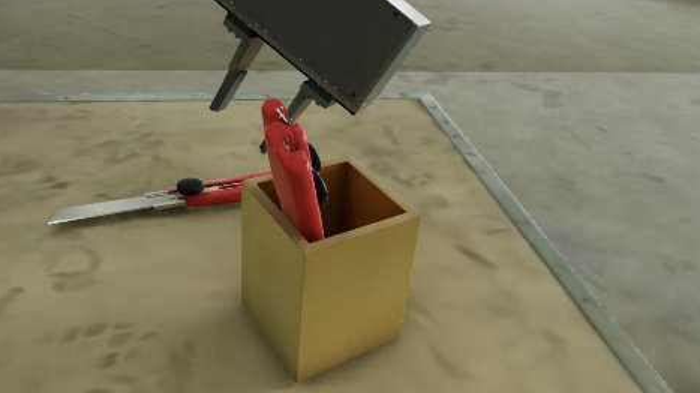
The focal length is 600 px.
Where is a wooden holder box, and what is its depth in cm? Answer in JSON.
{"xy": [364, 240], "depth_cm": 33.8}
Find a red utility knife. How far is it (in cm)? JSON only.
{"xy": [183, 192], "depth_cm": 49.4}
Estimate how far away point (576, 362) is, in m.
0.405
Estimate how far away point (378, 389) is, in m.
0.367
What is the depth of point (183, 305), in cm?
40.9
